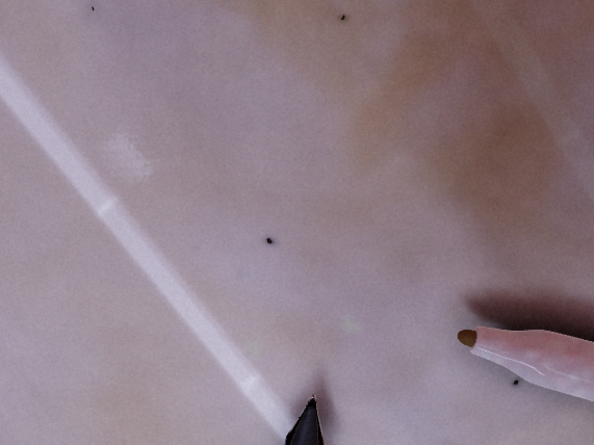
**Find the distance between the spot at pixel (x=323, y=235) and the white pen at (x=553, y=350).**
About 1.4 inches apart.

**Find the distance between the white pen at (x=553, y=350) and the camera.**
Looks like 5.1 inches.

**How far does the camera sit from the spot at pixel (x=323, y=235)?**
Roughly 5.2 inches from the viewpoint.

**Estimate the camera's range to the spot at pixel (x=501, y=38).**
It's roughly 4.7 inches from the lens.

**What's the range from the camera to the spot at pixel (x=586, y=433)?**
Around 5.7 inches.

**Depth check: is the spot at pixel (x=358, y=356) in front of the spot at pixel (x=433, y=50) from the camera's point of view?**
no

